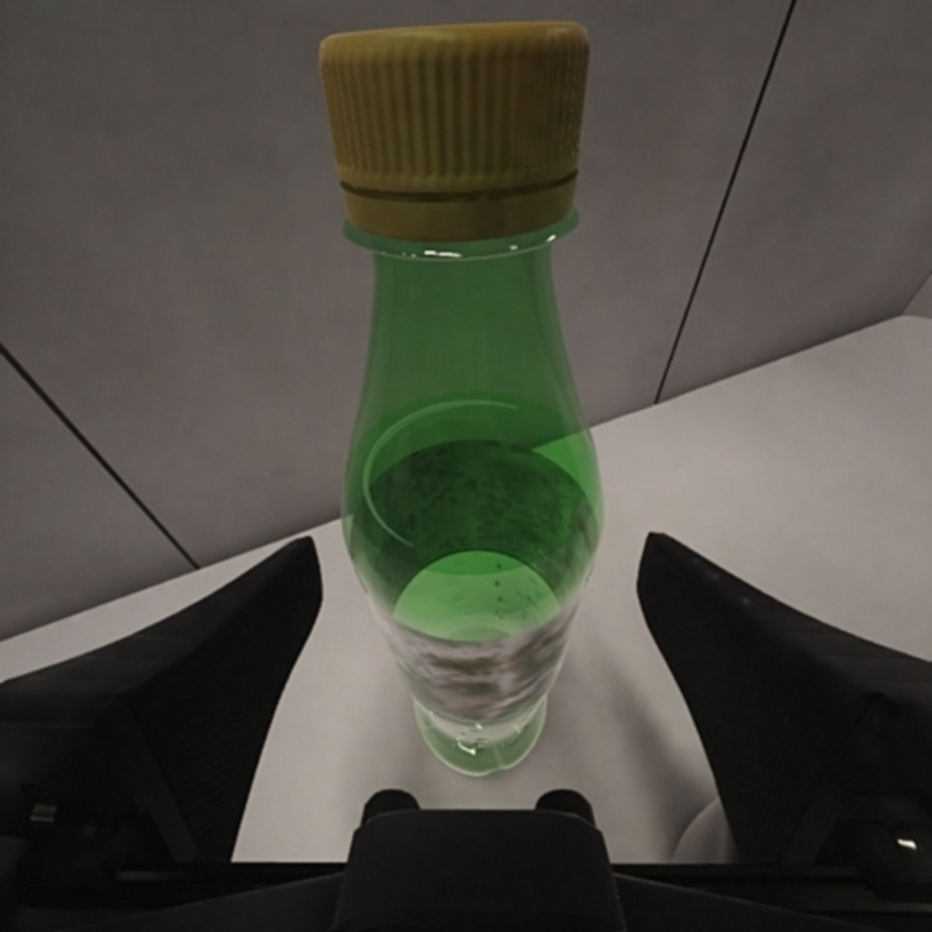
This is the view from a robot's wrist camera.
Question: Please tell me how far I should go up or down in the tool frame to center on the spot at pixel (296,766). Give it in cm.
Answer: Down: 14.0cm

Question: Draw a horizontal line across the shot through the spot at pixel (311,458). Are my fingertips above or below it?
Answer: Below

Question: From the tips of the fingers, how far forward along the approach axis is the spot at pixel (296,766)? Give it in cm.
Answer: About 2.3cm

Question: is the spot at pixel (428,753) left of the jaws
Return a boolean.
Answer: True

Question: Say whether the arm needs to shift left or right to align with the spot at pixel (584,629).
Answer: Right

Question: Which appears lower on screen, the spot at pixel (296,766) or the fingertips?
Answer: The spot at pixel (296,766)

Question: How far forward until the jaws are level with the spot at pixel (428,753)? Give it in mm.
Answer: About 28mm

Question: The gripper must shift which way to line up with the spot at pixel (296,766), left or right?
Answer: Left

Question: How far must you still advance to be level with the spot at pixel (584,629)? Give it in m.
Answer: About 0.085m

